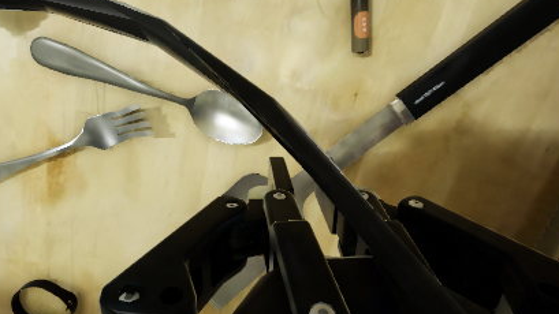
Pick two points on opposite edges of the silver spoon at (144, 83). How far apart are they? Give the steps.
Physical size ~ 19.3 cm
Edge pixels: (36, 38), (262, 133)
Apparent size = sqrt((262 - 36)**2 + (133 - 38)**2) = 245 px
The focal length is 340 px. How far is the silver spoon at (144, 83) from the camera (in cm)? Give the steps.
Distance = focal length * physical size / apparent size = 340 * 19.3 / 245 = 26.8 cm
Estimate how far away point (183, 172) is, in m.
0.310
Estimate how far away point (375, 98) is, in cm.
29.0
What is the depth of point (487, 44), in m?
0.259
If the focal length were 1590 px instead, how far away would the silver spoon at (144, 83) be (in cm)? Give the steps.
Distance = focal length * physical size / apparent size = 1590 * 19.3 / 245 = 125.3 cm
